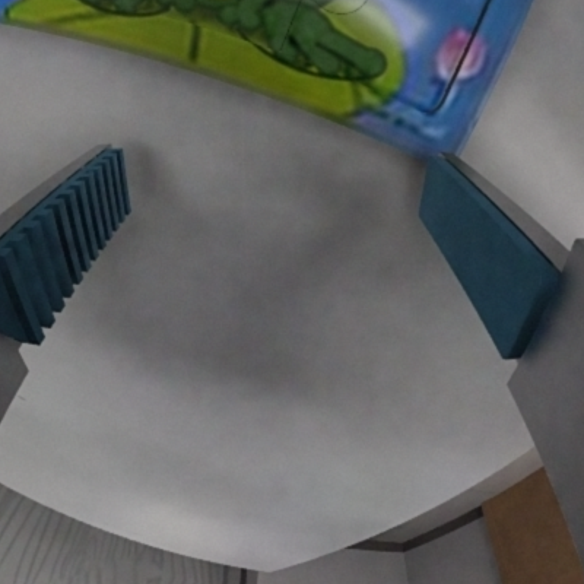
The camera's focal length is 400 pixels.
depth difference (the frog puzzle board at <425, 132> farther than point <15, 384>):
1.7 inches.
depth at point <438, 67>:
3.2 inches.
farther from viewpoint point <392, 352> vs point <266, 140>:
Point <392, 352>.
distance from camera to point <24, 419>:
7.4 inches.
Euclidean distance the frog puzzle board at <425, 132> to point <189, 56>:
2.5 inches.
